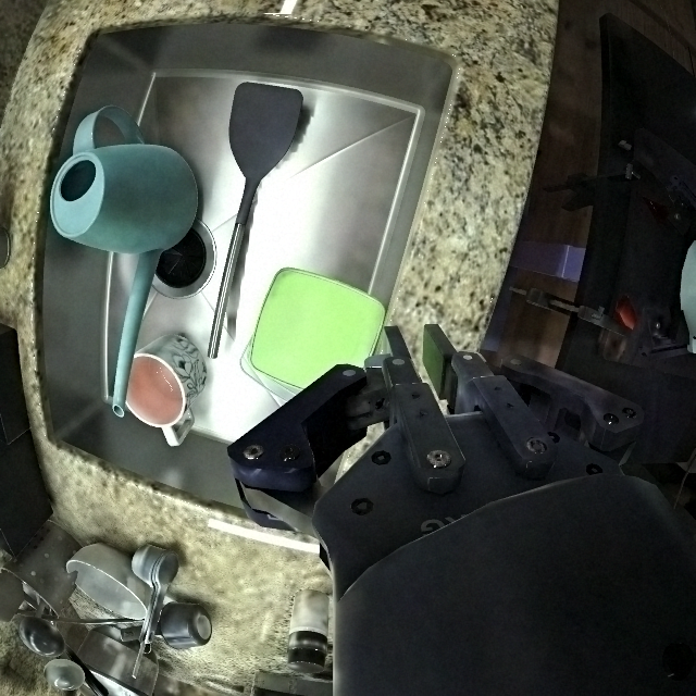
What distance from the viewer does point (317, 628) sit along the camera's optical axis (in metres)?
0.348

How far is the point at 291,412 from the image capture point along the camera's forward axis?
3.99 inches

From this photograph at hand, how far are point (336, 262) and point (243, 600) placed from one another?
0.514m

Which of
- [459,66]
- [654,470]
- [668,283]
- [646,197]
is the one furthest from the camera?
[654,470]

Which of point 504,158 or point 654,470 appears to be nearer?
point 504,158

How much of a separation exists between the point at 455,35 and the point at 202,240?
382 millimetres

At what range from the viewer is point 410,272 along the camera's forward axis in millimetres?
282

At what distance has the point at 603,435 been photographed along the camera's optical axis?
0.272 ft

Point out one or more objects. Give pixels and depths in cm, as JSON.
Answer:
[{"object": "gray measuring cups", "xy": [156, 563], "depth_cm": 34.2}, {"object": "teal watering can", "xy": [99, 197], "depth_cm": 24.4}, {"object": "mug", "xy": [153, 388], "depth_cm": 45.7}, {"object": "small spice bottle", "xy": [312, 611], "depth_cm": 37.1}, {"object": "gray utensil", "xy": [255, 103], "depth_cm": 34.3}, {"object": "green lid", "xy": [317, 309], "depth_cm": 31.2}]

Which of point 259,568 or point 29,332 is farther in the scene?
point 259,568

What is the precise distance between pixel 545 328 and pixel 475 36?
1187mm

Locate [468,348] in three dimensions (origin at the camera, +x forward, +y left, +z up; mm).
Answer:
(301, -107, 0)

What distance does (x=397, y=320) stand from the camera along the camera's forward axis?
0.294m

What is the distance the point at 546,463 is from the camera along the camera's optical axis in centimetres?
7.0

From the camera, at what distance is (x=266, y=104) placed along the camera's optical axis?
13.53 inches

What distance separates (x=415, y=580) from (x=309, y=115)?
0.464 metres

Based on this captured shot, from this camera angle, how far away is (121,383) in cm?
29.8

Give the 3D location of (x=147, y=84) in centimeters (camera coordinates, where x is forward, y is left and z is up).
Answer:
(34.1, 28.2, 37.0)
